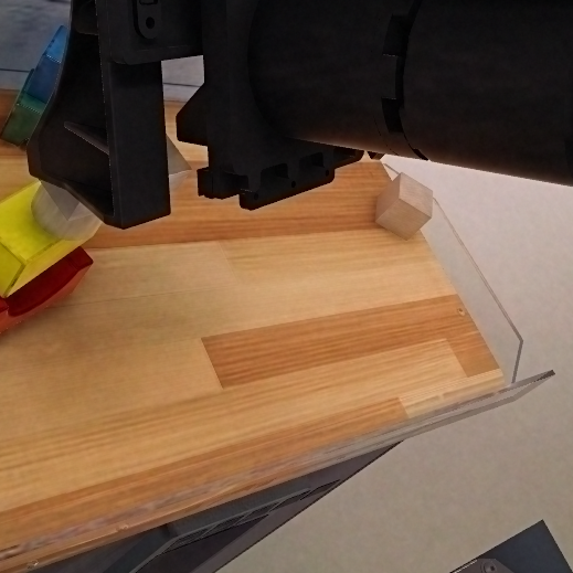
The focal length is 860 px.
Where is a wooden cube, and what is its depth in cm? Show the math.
Location: (410, 207)
Edges: (389, 231), (419, 182)
Size in the image = sqrt((419 - 389)^2 + (231 - 182)^2) = 57 px
Physical size ≈ 4.0 cm
Depth = focal length * physical size / size in the image = 860 * 4.0 / 57 = 60.4 cm
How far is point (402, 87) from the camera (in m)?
0.239
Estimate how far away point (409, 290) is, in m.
0.584
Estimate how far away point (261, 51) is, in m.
0.259
